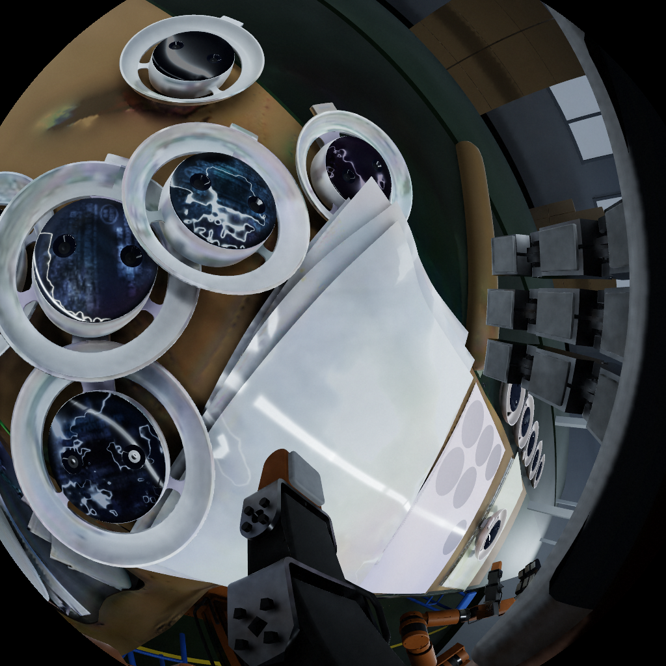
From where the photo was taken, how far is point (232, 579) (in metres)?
0.162

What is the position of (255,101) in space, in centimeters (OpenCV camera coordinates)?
(-8.3, -24.8, 20.6)

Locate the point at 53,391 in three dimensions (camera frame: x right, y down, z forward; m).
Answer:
(-0.186, 0.039, 0.108)

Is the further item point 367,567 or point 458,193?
point 458,193

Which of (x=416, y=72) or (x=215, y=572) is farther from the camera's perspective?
(x=416, y=72)

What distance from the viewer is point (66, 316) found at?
0.091 m

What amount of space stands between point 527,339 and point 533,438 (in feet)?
1.048

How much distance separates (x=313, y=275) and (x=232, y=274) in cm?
6.6

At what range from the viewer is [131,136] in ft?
0.467

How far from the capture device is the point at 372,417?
258 millimetres

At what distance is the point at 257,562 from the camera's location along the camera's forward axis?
0.063 m

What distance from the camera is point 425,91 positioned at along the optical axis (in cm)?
41.8

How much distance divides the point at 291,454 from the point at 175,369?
0.115 meters

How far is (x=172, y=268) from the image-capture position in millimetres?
138

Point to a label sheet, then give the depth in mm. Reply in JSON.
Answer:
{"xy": [425, 534], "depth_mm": 330}

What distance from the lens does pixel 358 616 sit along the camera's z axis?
49 millimetres

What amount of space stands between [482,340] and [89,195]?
0.504m

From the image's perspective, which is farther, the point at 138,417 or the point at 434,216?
the point at 434,216
